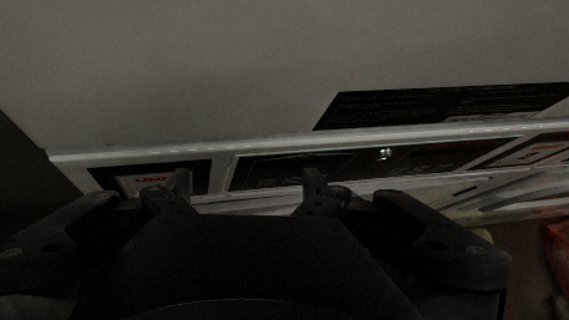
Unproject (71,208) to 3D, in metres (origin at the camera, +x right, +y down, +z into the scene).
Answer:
(-0.074, 0.017, 0.124)

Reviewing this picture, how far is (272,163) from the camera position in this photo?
0.41 m

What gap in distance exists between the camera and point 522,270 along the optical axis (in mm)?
1632

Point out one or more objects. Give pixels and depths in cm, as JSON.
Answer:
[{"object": "dryer door", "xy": [557, 191], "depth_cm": 85.4}]

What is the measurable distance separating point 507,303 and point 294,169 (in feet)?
4.94

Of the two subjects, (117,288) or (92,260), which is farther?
(92,260)

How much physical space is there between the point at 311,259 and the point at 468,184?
0.71 metres

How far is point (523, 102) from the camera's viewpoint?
360 millimetres

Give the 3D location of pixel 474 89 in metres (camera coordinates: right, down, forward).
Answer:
(0.151, -0.058, 0.313)

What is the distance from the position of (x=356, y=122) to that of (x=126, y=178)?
0.24m

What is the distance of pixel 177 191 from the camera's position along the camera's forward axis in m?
0.16

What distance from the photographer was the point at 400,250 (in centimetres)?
15.2

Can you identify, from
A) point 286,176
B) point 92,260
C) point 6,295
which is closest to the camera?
point 6,295

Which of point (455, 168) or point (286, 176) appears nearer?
point (286, 176)

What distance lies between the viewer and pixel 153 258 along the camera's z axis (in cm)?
5.4

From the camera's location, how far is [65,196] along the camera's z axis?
114.1cm

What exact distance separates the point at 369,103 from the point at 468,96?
0.289 feet

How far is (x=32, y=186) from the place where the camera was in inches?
39.61
